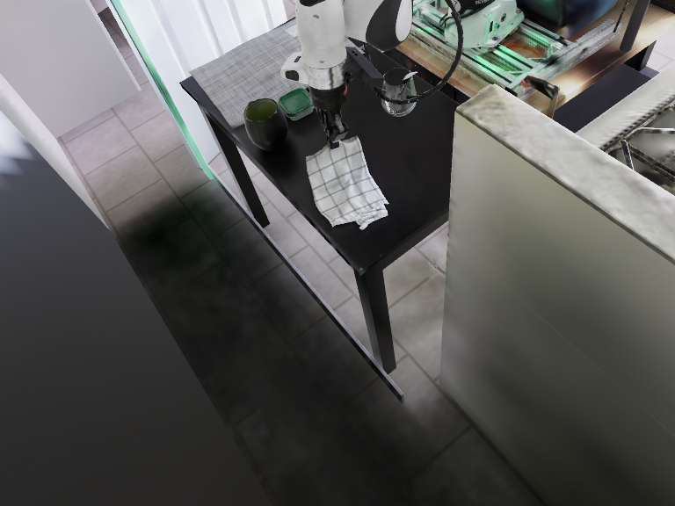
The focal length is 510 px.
- How much extra depth does the dark green mug at <274, 130> have over pixel <338, 29>?
- 0.36 meters.
- How much extra depth does the white checkered towel at <336, 184> have over pixel <398, 17>?
- 0.33 meters.
- How much extra depth does pixel <389, 179> have over pixel <641, 132>?
- 0.29 meters.
- What is the depth value of pixel <370, 171>?
- 1.24 meters.
- Estimate the distance between the camera and pixel <269, 170>.
- 1.29 meters.
- Tell me the distance from the viewpoint to pixel <406, 212>.
- 1.16 meters.
